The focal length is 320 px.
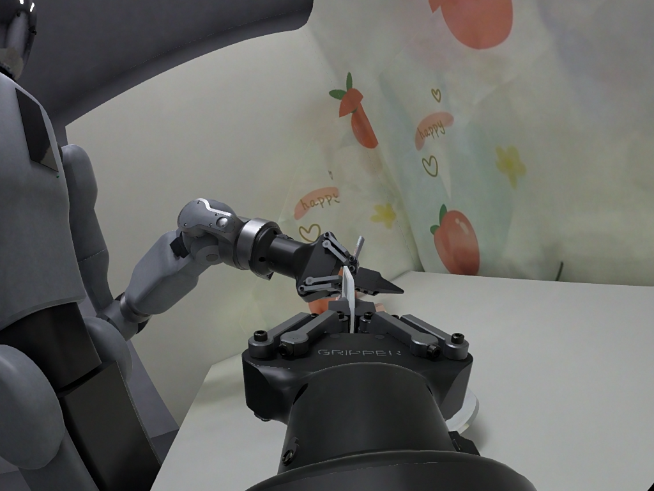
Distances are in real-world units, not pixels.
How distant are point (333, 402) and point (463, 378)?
63 mm

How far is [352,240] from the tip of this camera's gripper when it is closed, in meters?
0.624

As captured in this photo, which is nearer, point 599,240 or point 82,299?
point 599,240

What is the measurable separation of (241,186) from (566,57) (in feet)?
2.463

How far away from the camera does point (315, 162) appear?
84.4 centimetres

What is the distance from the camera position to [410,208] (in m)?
0.824

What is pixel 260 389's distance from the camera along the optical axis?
108 mm

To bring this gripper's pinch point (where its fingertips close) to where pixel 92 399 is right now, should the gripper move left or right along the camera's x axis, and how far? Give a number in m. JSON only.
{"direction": "left", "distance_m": 0.304}

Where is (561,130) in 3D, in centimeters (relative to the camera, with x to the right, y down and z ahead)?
(31.1, -15.2, 32.7)

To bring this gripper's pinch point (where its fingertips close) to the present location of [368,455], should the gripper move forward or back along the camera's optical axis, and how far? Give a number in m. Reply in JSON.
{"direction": "back", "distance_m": 0.192}

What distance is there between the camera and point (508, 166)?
0.458 meters

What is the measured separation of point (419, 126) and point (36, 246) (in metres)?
0.719

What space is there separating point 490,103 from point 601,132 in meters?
0.199

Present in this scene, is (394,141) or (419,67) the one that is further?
(394,141)

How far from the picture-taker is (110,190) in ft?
2.437

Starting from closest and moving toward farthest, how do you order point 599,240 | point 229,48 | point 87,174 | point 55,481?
point 55,481 < point 599,240 < point 87,174 < point 229,48

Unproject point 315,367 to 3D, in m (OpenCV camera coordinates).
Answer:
(-0.004, 0.044, 0.110)

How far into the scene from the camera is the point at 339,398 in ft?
0.243

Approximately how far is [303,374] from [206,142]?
82.5 centimetres

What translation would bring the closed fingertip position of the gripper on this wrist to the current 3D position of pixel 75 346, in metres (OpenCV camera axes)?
(-0.332, 0.089, 0.068)

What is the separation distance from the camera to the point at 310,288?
0.376m

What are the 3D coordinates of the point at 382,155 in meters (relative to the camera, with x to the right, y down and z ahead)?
(0.151, -0.242, 0.832)

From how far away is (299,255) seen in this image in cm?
39.7

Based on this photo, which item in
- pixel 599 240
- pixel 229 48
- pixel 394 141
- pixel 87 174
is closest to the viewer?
pixel 599 240

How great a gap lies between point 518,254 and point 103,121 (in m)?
1.107

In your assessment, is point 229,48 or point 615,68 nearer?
point 615,68

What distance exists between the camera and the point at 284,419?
0.101 meters
